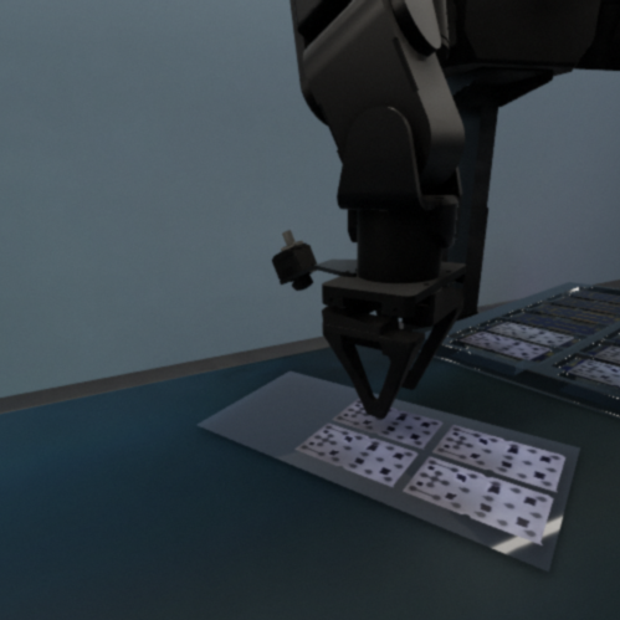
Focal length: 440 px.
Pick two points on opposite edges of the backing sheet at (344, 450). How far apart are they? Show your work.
Real size ≈ 25.5 cm
Opposite edges: (212, 415), (563, 509)
Size in the image = √((563 - 212)² + (509 - 415)²) = 363 px
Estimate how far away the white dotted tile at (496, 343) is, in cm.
44.6
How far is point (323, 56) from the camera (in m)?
0.257
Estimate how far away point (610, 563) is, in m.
0.221
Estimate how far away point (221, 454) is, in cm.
32.5
